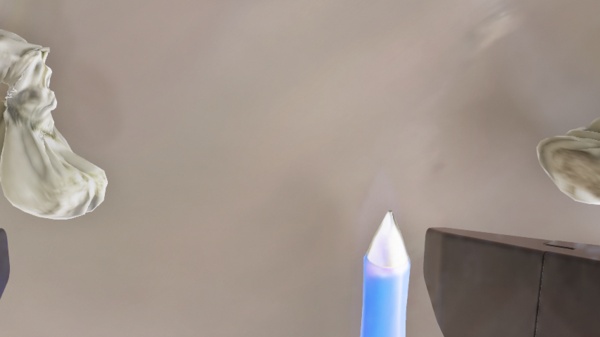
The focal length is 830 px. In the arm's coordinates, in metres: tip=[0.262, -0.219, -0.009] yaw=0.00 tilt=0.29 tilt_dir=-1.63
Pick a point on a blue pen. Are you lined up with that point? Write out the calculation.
Blue pen: at (391, 300)
Going straight down, the gripper lands at: (229, 87)
Offset right in the image: about 0.046 m
Offset up in the image: about -0.064 m
Image right, in the arm's axes = (cos(yaw), sin(yaw)) = (cos(0.00), sin(0.00)) = (1.000, 0.000)
Image up, in the arm's axes = (-sin(yaw), cos(yaw)) = (0.000, 1.000)
Move = offset right * image right + offset up * image up = 0.046 * (1.000, 0.000) + (-0.064) * (0.000, 1.000) = (0.046, -0.064) m
Target = tip + move = (0.262, -0.219) + (0.046, -0.064) = (0.308, -0.283) m
Distance to move = sqrt(0.046^2 + (-0.064)^2) = 0.079 m
Lined up (within 0.02 m)? 0.079 >= 0.02, so no
